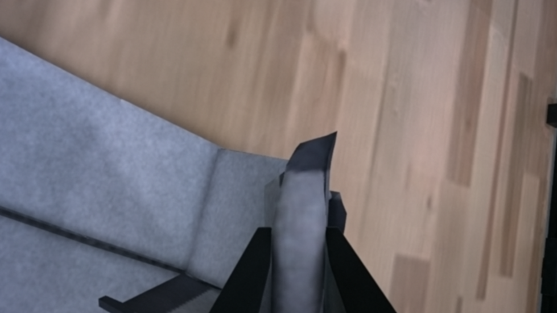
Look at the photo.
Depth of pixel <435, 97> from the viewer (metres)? 0.494 m
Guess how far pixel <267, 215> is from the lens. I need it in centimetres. 21.0 cm
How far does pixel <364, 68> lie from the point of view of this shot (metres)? 0.443 m
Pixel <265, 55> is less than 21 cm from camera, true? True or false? false
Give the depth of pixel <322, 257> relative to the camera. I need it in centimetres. 13.0 cm
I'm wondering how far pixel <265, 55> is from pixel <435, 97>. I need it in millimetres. 185 mm
